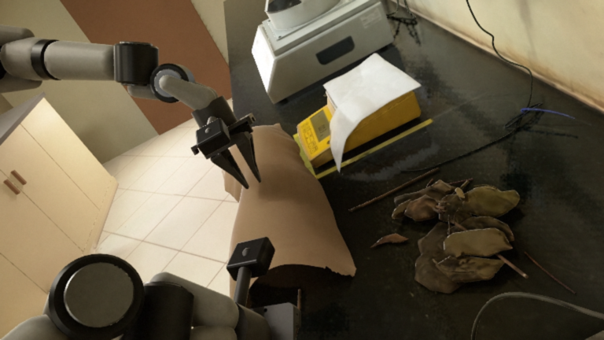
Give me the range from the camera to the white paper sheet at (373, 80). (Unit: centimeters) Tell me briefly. Estimated at 87.9 centimetres.
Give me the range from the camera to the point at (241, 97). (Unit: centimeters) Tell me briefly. Estimated at 135.7 centimetres.
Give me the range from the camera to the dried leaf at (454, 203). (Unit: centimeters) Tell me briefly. Estimated at 61.5 centimetres.
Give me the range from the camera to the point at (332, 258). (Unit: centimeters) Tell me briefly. Estimated at 64.1 centimetres.
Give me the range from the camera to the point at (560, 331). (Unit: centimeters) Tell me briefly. Estimated at 45.0 centimetres.
